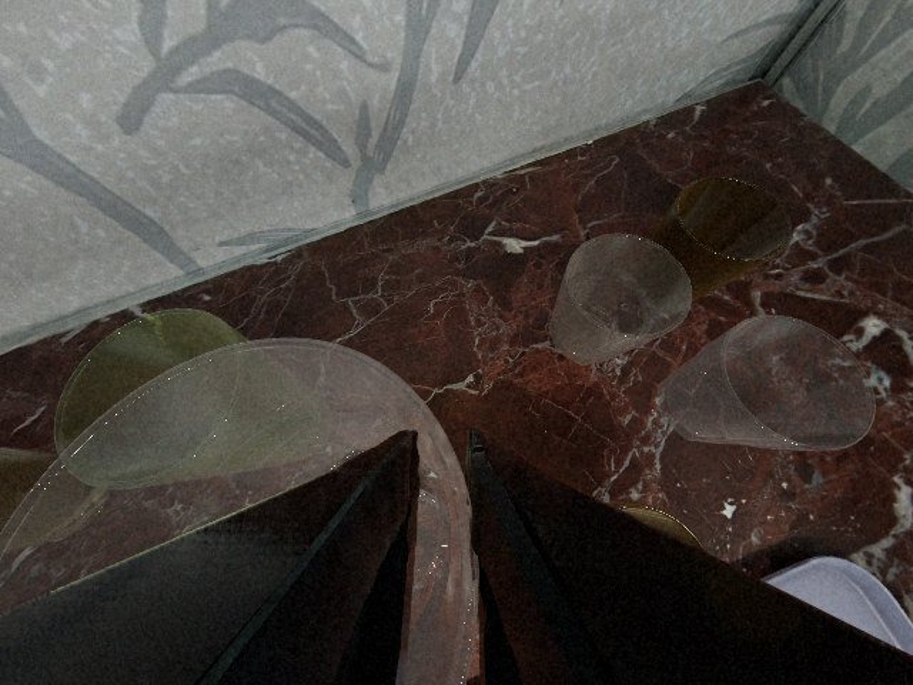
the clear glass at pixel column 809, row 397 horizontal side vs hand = right
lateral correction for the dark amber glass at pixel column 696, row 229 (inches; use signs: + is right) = 8.4
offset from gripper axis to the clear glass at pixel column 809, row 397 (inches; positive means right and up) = (9.5, -1.8)
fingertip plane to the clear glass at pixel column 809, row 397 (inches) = 5.4
